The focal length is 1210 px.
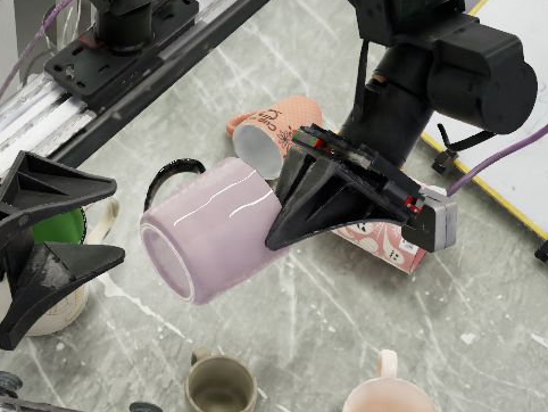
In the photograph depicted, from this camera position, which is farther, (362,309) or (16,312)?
(362,309)

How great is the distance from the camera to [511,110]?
0.883 m

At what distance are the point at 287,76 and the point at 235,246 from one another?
53.5cm

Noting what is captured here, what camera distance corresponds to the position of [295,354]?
1.180 meters

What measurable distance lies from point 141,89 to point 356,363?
0.415 metres

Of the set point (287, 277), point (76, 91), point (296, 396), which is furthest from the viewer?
point (76, 91)

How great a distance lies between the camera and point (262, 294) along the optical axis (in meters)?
1.217

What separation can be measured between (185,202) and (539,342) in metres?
0.479

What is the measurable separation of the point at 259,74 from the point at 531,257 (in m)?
0.371

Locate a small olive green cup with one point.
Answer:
[219,404]

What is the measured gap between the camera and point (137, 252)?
1.230 meters

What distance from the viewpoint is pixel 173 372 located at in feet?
3.783

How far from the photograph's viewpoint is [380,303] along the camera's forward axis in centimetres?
122.7

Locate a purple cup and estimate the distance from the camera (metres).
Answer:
(213, 244), 0.889 metres

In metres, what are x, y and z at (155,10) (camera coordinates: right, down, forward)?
(-0.137, -0.224, 1.384)

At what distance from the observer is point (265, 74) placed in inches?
55.02

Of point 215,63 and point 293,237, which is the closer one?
point 293,237

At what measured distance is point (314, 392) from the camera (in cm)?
115.8

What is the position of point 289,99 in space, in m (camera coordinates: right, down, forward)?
(0.017, -0.115, 1.313)
